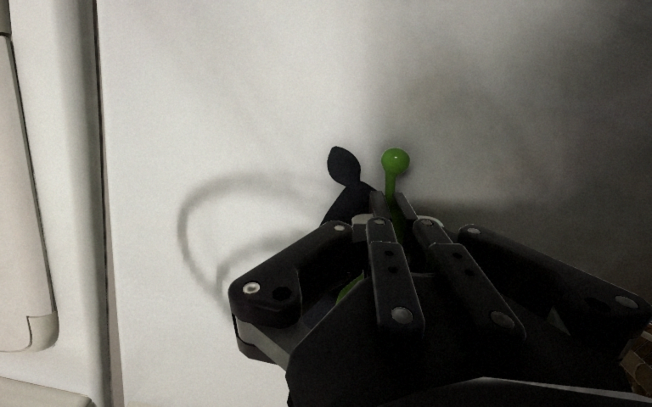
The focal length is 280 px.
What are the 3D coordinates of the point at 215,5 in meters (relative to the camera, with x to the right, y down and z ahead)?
(-0.055, -0.098, 0.136)

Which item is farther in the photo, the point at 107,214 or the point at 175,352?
the point at 175,352

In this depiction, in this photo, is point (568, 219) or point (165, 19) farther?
point (568, 219)

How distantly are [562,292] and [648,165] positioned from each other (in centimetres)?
14.2

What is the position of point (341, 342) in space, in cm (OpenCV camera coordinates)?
(0.4, 3.6, 7.1)

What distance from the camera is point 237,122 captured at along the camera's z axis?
16.0 centimetres

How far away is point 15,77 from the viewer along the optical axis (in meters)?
0.15

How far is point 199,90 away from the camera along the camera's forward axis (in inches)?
6.02

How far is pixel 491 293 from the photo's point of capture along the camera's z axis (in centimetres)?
7.9

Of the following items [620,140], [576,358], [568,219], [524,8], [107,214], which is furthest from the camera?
[107,214]

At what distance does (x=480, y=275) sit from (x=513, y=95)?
0.374ft

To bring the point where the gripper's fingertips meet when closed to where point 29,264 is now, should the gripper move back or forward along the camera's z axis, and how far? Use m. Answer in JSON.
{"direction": "forward", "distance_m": 0.025}

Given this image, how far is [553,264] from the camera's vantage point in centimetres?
9.7

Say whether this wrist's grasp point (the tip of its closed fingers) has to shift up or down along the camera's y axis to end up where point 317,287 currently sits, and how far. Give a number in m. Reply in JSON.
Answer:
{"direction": "down", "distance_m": 0.032}

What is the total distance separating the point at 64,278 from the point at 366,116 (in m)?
0.25

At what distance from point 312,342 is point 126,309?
231 mm

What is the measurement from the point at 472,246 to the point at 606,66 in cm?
12.3

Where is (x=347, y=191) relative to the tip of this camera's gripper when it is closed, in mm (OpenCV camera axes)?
(-23, -9, -1)

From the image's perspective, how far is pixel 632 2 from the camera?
0.434 ft

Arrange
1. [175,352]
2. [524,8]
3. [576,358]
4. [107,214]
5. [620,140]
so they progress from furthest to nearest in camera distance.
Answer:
[175,352], [107,214], [620,140], [524,8], [576,358]

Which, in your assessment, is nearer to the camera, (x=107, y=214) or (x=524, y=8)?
(x=524, y=8)

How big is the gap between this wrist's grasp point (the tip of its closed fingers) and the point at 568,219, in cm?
11.9

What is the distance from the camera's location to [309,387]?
6.2cm

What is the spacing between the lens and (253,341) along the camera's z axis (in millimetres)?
87

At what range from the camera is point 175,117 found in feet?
0.52

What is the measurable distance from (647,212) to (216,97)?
270 millimetres

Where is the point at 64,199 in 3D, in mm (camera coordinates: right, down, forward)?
(-170, -2, 180)
